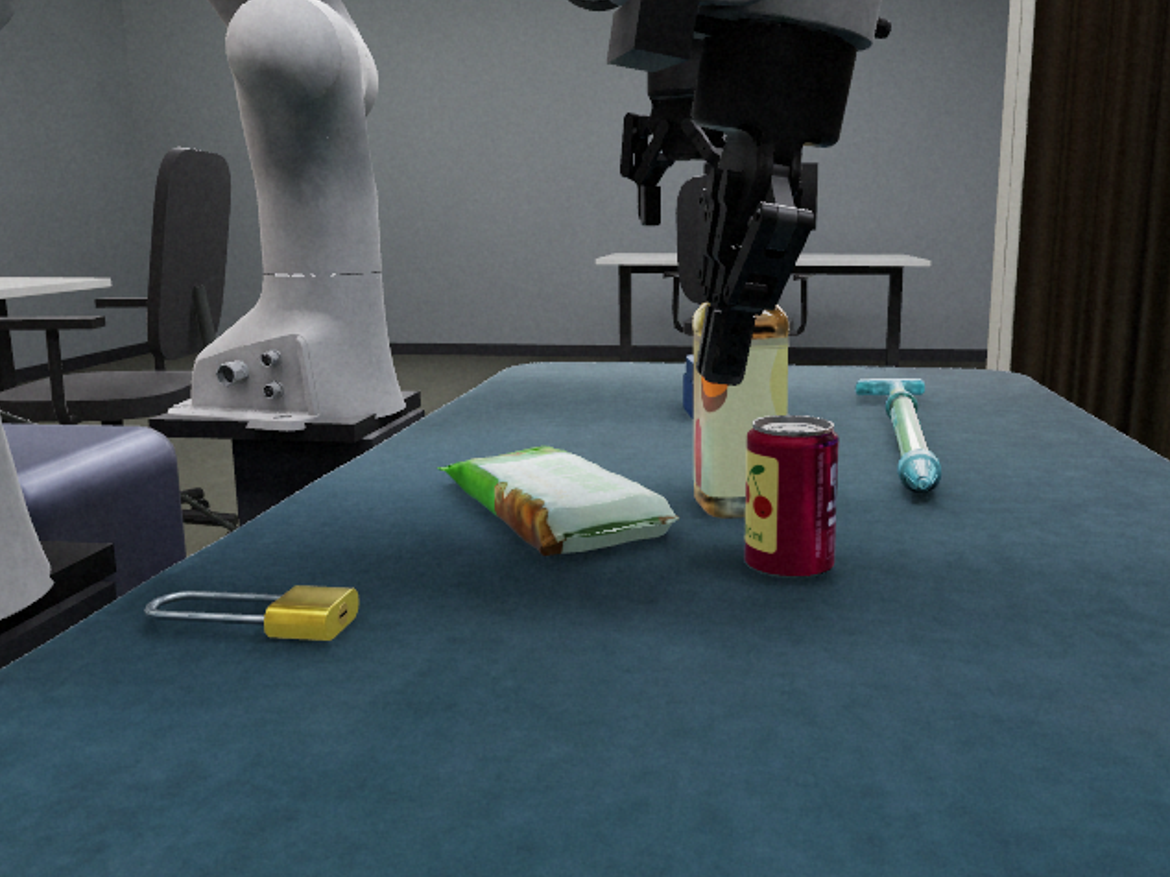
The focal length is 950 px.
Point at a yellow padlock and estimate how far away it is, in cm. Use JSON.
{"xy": [288, 615], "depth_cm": 46.2}
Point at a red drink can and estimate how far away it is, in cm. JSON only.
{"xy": [787, 449], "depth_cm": 52.7}
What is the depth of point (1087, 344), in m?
1.517
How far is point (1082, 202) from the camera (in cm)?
150.2
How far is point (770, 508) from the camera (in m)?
0.537
